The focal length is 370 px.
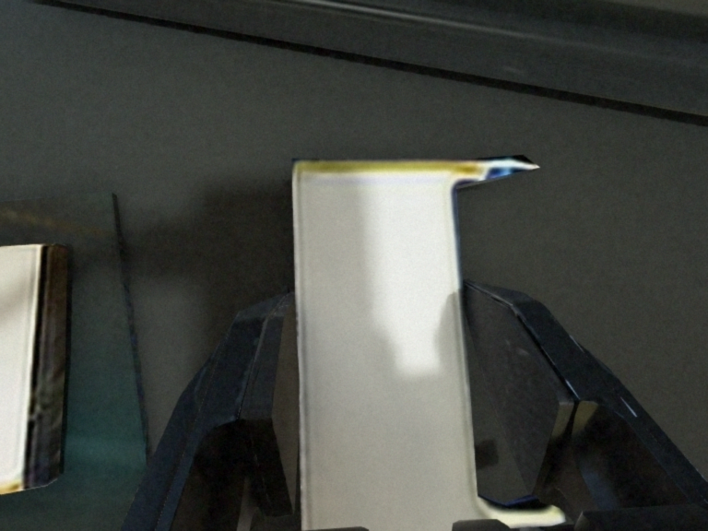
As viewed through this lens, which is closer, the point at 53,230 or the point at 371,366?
the point at 371,366

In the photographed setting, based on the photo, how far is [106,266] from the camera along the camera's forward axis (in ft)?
0.402

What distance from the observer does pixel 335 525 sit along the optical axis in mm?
90

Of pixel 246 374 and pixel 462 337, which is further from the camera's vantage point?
pixel 462 337

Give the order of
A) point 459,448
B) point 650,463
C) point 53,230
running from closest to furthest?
point 650,463
point 459,448
point 53,230

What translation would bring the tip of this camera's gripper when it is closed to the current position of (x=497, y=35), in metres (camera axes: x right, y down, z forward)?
(0.040, -0.083, 0.013)

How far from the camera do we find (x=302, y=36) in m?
0.132

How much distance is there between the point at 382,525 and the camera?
0.296 ft

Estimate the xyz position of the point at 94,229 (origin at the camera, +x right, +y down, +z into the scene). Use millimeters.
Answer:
(-88, -12, 125)

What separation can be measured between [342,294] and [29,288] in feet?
0.319

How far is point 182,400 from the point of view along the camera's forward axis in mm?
66

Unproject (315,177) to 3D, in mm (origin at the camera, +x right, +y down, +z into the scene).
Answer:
(-11, -25, 103)

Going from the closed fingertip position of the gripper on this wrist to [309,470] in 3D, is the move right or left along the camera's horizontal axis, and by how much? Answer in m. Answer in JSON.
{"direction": "left", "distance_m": 0.018}

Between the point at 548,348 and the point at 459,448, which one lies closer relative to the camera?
the point at 548,348

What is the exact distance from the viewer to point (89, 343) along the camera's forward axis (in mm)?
119

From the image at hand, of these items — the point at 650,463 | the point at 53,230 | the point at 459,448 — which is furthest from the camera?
the point at 53,230

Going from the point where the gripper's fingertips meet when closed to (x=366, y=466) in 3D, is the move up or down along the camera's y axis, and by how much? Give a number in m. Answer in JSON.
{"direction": "down", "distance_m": 0.043}

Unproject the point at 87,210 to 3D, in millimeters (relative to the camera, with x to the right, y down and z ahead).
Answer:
(-91, -19, 126)

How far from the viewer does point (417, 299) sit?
0.324ft

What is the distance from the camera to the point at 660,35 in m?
0.120

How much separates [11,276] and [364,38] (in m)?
0.137

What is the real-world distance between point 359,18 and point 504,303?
10.4 cm

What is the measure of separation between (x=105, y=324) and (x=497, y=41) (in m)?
0.158

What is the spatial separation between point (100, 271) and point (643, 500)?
146 millimetres

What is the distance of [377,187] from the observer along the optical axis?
0.338ft

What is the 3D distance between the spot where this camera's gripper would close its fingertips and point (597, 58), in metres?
0.106
